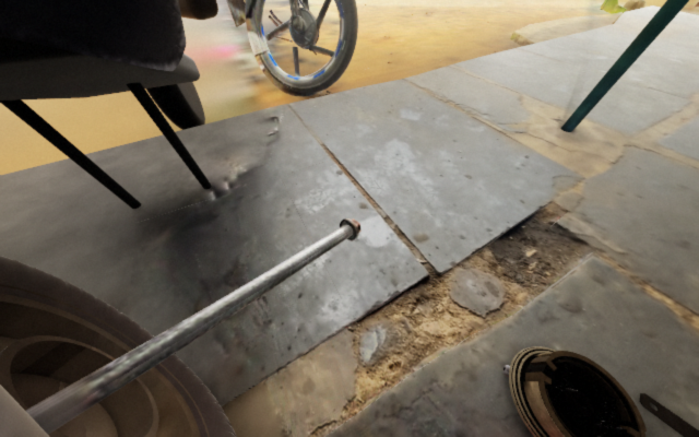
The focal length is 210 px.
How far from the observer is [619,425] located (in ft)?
0.98

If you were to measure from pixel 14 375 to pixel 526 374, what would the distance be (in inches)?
24.55

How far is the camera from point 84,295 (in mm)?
290

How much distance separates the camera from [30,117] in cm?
40.4

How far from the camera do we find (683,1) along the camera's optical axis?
21.82 inches

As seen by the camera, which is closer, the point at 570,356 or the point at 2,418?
the point at 2,418

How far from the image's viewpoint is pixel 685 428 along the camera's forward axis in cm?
33.5

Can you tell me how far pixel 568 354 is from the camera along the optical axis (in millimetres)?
338

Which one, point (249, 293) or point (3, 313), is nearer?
point (249, 293)

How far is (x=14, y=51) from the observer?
16.9 cm

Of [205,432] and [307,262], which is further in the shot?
[205,432]

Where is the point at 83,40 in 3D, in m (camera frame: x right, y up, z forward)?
(-0.149, 0.099, 0.120)

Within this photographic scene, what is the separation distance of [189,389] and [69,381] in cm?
12.8

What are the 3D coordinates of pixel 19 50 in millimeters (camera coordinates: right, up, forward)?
(-262, 133, 170)

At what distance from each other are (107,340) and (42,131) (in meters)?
0.46

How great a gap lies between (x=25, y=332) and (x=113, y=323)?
0.08 m

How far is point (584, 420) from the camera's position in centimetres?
31.5
